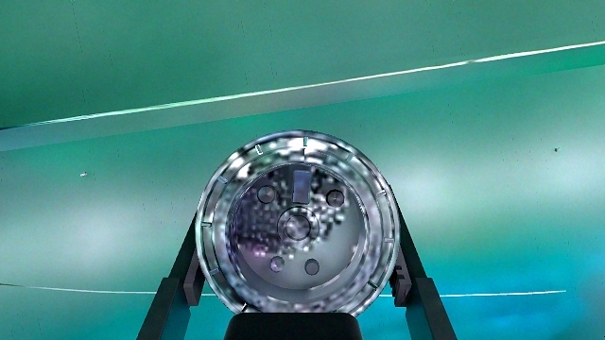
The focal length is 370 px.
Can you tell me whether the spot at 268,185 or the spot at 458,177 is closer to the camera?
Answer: the spot at 268,185
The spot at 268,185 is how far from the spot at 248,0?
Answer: 274 mm
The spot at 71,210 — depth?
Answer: 334 mm
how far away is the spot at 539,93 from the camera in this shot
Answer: 336 mm
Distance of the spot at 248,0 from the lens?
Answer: 345 mm
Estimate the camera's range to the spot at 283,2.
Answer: 345 mm
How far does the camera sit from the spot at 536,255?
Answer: 334 mm
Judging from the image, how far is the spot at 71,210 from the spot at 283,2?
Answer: 269 mm
